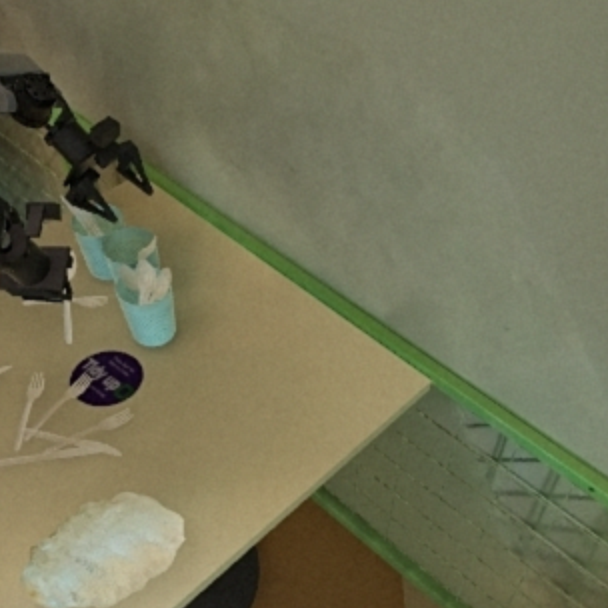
1. Would you say pixel (35, 379) or the white plastic bag at (103, 563) is farther from the camera?
[A] pixel (35, 379)
[B] the white plastic bag at (103, 563)
[A] pixel (35, 379)
2. Would you say pixel (129, 207) or pixel (71, 429) is farther from the camera?
[A] pixel (71, 429)
[B] pixel (129, 207)
[B] pixel (129, 207)
3. Would you say the blue cup at (159, 327) or pixel (21, 251) is farther from the camera?
[A] the blue cup at (159, 327)
[B] pixel (21, 251)
[A] the blue cup at (159, 327)
4. Would you say pixel (215, 411) or pixel (225, 561) is farther from the camera?
[A] pixel (215, 411)
[B] pixel (225, 561)
[A] pixel (215, 411)
